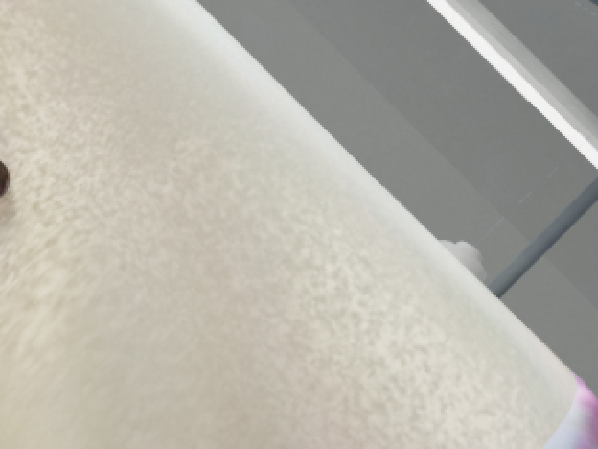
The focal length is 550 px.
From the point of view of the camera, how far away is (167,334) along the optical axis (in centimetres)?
13.5

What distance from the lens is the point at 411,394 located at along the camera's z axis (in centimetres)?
15.1

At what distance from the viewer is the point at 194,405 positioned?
135mm

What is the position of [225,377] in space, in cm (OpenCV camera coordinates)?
(-2.0, 3.8, 13.8)

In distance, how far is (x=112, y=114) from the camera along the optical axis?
0.451ft

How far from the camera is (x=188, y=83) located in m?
0.147

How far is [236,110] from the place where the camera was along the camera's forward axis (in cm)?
15.1

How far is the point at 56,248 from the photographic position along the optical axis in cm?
13.0

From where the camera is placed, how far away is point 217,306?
139 millimetres

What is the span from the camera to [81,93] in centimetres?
13.6
